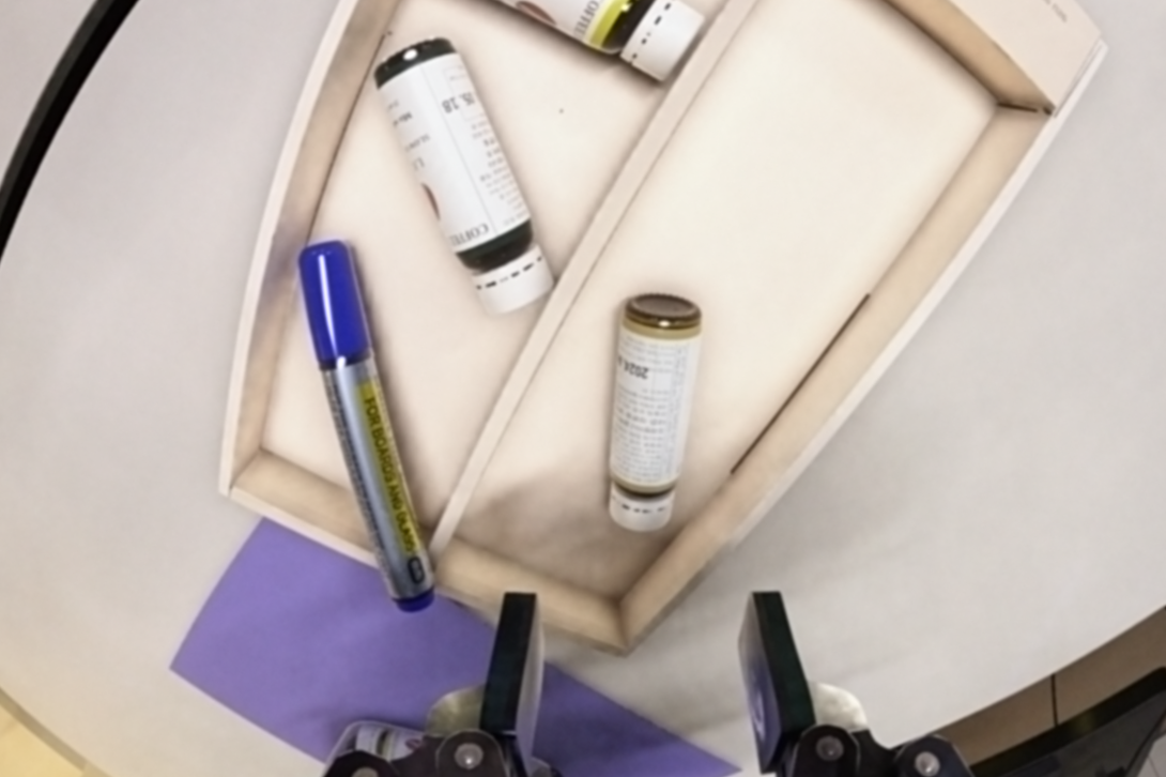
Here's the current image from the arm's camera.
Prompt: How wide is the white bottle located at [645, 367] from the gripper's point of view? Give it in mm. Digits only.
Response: 23

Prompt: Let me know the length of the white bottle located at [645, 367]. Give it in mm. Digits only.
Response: 65

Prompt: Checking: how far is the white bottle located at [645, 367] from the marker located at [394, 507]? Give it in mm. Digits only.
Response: 93

